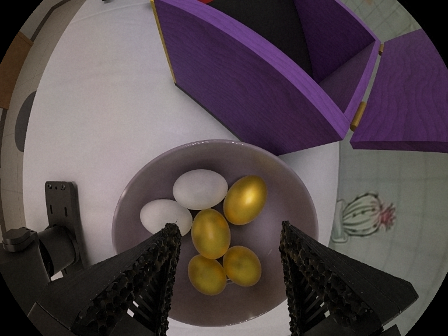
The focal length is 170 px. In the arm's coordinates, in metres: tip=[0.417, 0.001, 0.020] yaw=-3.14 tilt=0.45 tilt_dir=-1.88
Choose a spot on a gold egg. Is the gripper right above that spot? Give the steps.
Gold egg: pixel (209, 238)
Going straight down, the gripper lands at: (216, 201)
Offset right in the image ≈ -0.010 m
Offset up in the image ≈ -0.032 m
Image right, in the arm's axes = (cos(yaw), sin(yaw)) = (cos(-3.14), sin(-3.14)) = (-1.000, -0.002)
Image up, in the arm's axes = (-sin(yaw), cos(yaw)) = (0.002, -1.000)
Move = offset right × image right + offset up × image up = -0.010 × (-1.000, -0.002) + (-0.032) × (0.002, -1.000) = (0.010, 0.032) m
Target = tip + move = (0.417, 0.001) + (0.010, 0.032) = (0.427, 0.033) m
Distance to move = √(0.010² + 0.032²) = 0.034 m
Lined up (within 0.02 m)? 0.034 ≥ 0.02, so no
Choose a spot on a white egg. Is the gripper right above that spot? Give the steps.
White egg: pixel (188, 190)
Going straight down, the gripper lands at: (216, 201)
Offset right in the image ≈ -0.030 m
Offset up in the image ≈ 0.018 m
Image right, in the arm's axes = (cos(yaw), sin(yaw)) = (cos(-3.14), sin(-3.14)) = (-1.000, -0.002)
Image up, in the arm's axes = (-sin(yaw), cos(yaw)) = (0.002, -1.000)
Move = offset right × image right + offset up × image up = -0.030 × (-1.000, -0.002) + 0.018 × (0.002, -1.000) = (0.030, -0.018) m
Target = tip + move = (0.417, 0.001) + (0.030, -0.018) = (0.447, -0.017) m
Distance to move = √(0.030² + (-0.018)²) = 0.035 m
Lined up (within 0.02 m)? 0.035 ≥ 0.02, so no
